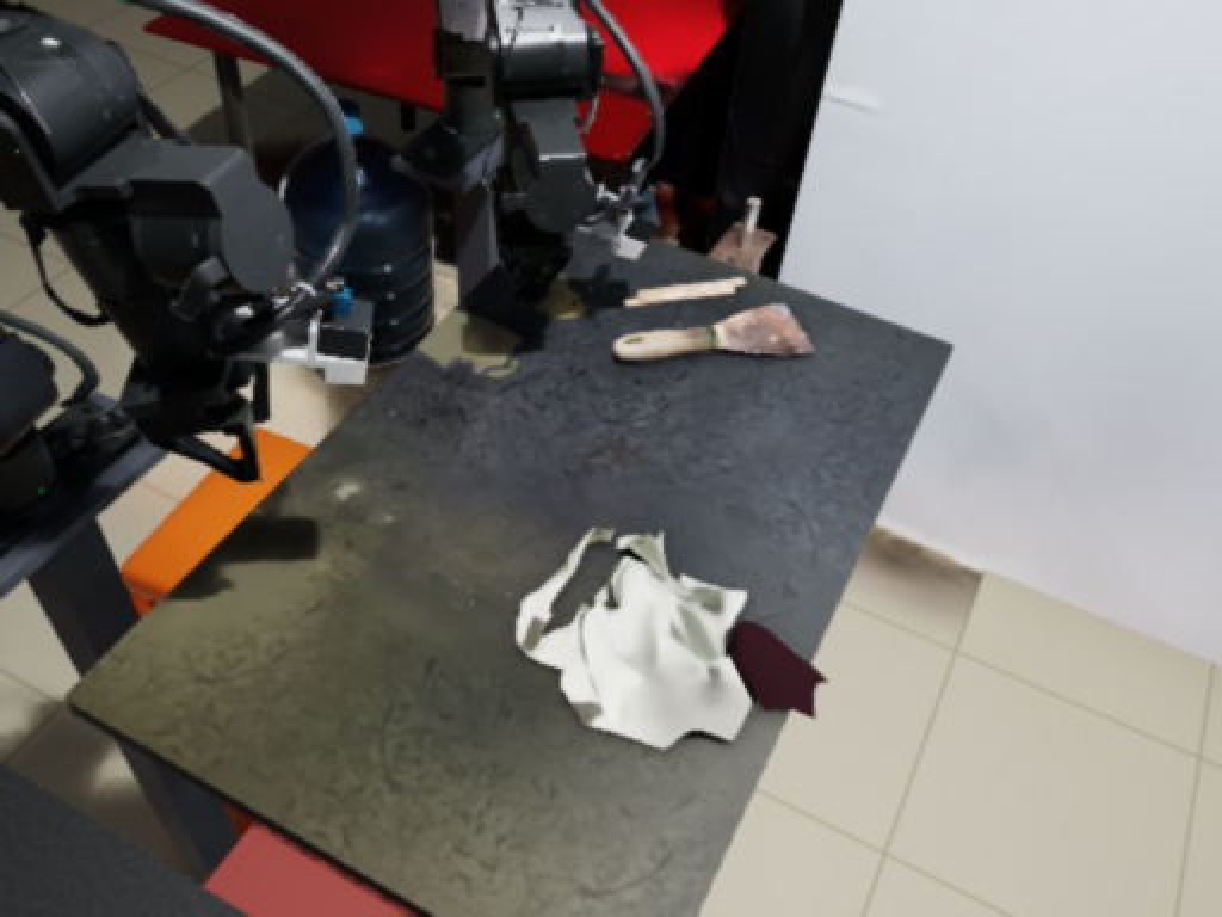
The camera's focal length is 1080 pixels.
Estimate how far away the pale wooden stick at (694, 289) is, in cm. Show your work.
True size ≈ 13.0 cm
Edge pixels: (625, 299), (746, 283)
Size in pixels = sqrt((746 - 625)^2 + (299 - 283)^2) = 122 px
Distance from the camera = focal length * true size / size in pixels = 1080 * 13.0 / 122 = 115.1 cm
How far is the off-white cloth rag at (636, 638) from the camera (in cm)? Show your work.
True size ≈ 18.6 cm
Edge pixels: (549, 575), (745, 716)
Size in pixels = sqrt((745 - 549)^2 + (716 - 575)^2) = 241 px
Distance from the camera = focal length * true size / size in pixels = 1080 * 18.6 / 241 = 83.4 cm
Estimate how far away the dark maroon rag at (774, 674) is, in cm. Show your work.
True size ≈ 8.6 cm
Edge pixels: (730, 630), (815, 716)
Size in pixels = sqrt((815 - 730)^2 + (716 - 630)^2) = 121 px
Distance from the camera = focal length * true size / size in pixels = 1080 * 8.6 / 121 = 76.8 cm
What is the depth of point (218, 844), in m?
1.298
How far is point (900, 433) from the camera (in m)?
0.984
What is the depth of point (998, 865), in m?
1.593
